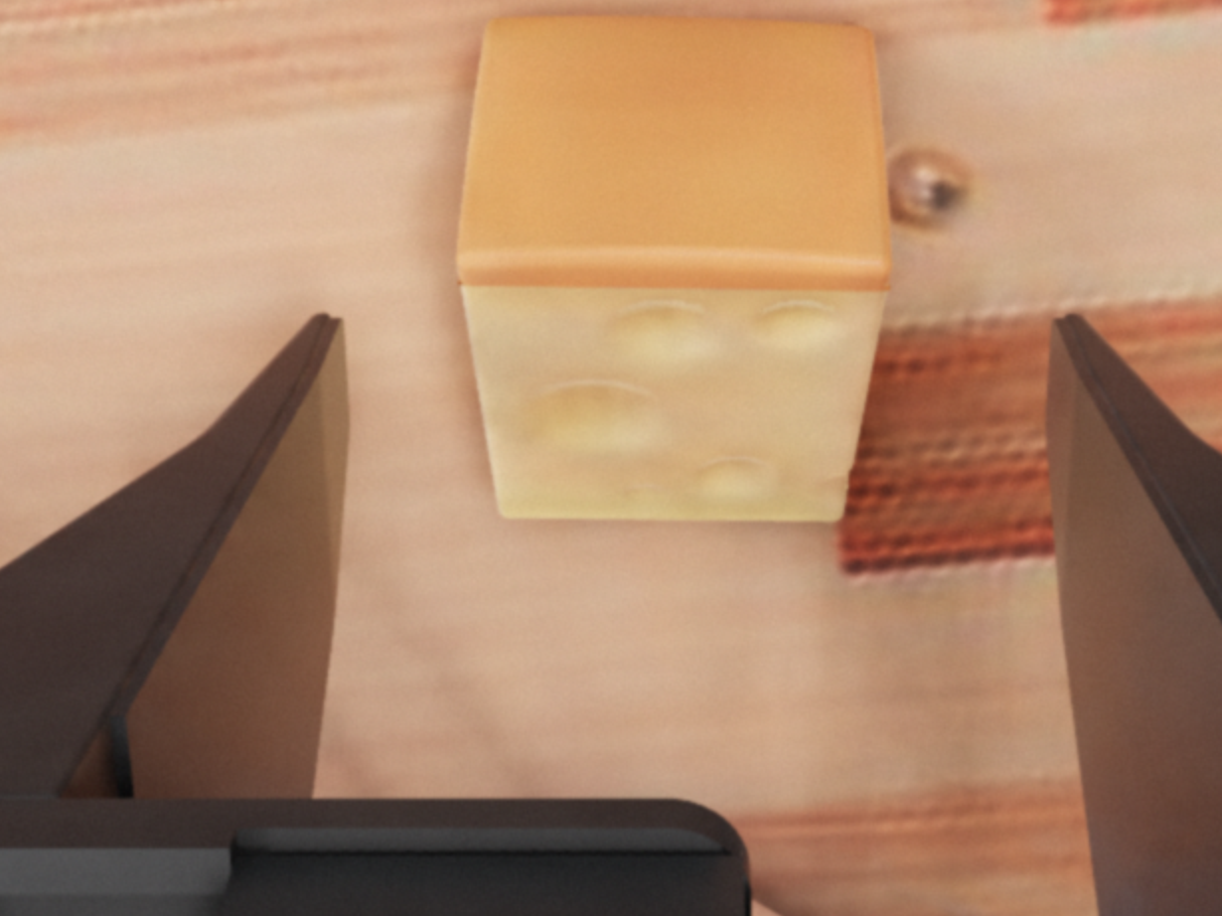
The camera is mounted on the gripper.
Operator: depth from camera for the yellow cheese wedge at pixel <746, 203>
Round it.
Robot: 19 cm, roughly.
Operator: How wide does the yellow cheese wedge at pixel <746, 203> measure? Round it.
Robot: roughly 4 cm
